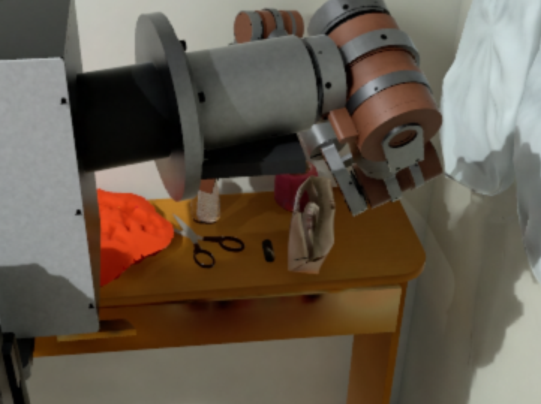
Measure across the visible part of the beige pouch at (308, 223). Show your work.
True size: about 7.6 cm
Edges: (290, 222), (333, 226)
Apparent size = sqrt((333 - 290)^2 + (226 - 222)^2) = 43 px
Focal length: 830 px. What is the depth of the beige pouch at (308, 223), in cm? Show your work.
Depth = focal length * true size / apparent size = 830 * 7.6 / 43 = 146.7 cm
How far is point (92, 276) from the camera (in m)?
0.760
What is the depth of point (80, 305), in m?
0.774
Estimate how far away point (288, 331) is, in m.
1.491
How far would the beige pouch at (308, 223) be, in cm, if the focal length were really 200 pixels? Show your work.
Depth = focal length * true size / apparent size = 200 * 7.6 / 43 = 35.3 cm
